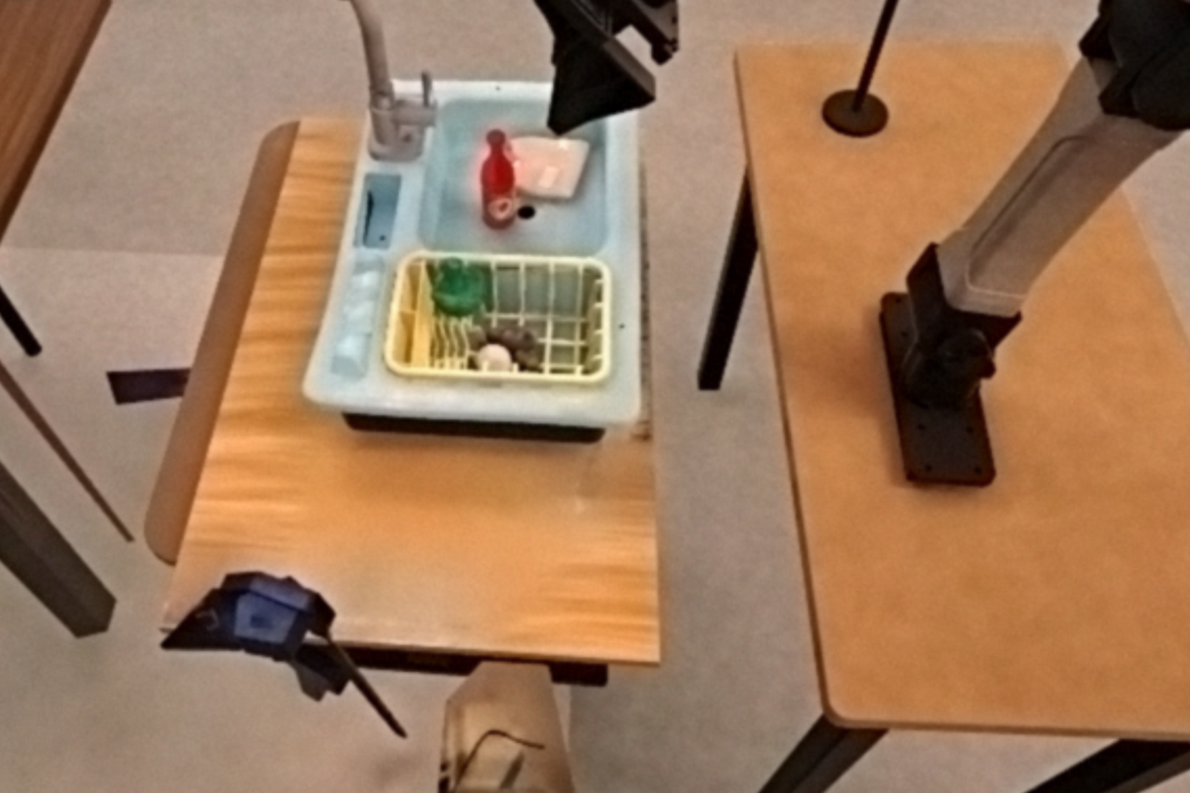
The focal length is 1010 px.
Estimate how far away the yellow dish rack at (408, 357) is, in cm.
84.1
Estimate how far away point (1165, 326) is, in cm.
95.1
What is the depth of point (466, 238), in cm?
97.5
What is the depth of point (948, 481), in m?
0.847
